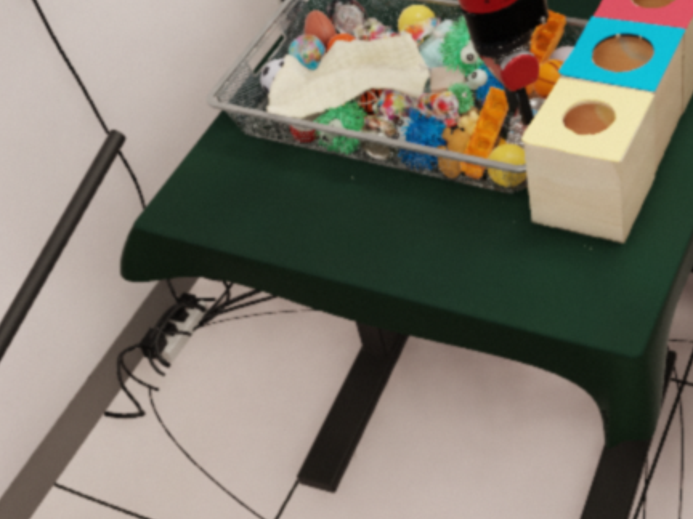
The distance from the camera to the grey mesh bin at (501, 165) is 5ft.
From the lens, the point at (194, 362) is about 8ft away.
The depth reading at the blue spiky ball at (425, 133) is 5ft.
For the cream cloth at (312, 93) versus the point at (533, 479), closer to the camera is the cream cloth at (312, 93).
